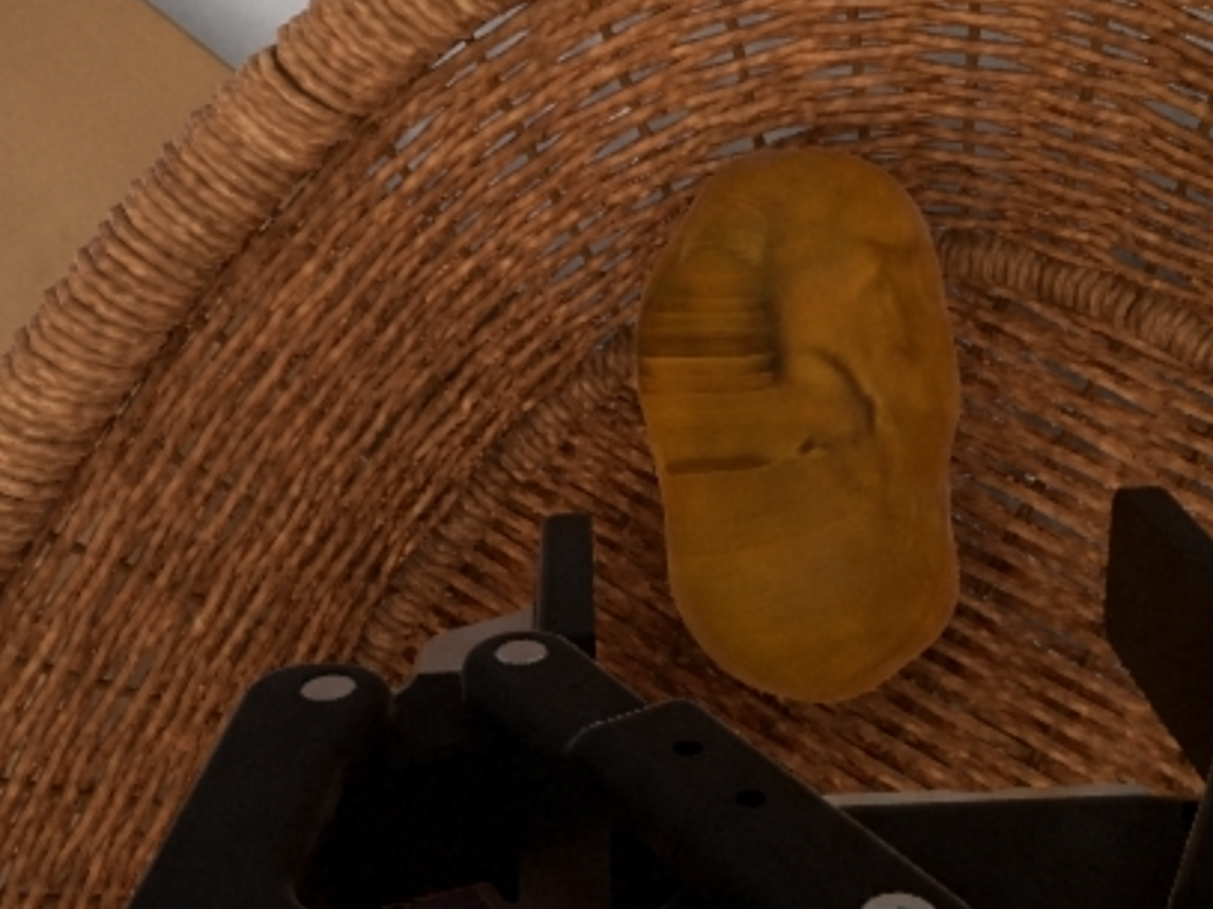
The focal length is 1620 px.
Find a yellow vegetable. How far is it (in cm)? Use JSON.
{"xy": [827, 600], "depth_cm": 23.9}
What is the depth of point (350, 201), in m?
0.271
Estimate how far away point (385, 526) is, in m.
0.305
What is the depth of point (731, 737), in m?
0.136
